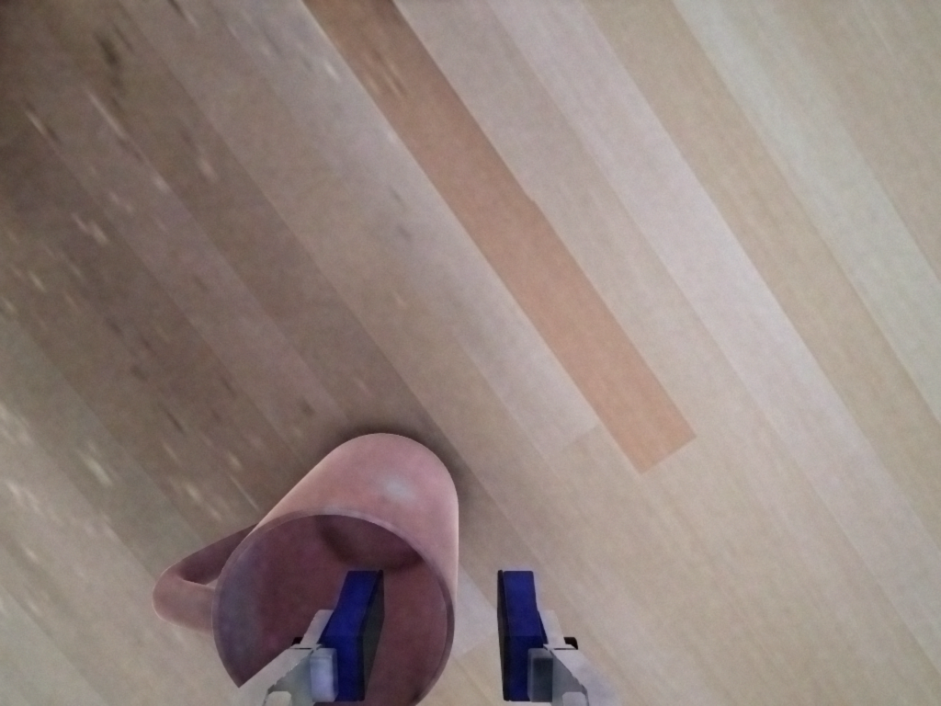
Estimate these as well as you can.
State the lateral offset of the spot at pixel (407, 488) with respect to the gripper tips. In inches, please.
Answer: 0.5in left
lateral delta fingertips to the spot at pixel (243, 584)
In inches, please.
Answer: 2.8in left
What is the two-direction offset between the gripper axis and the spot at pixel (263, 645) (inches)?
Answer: 2.6in left, 1.0in down
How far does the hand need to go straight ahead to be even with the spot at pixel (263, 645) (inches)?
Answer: 0.2in
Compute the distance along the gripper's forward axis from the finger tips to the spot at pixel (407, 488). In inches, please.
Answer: 0.8in
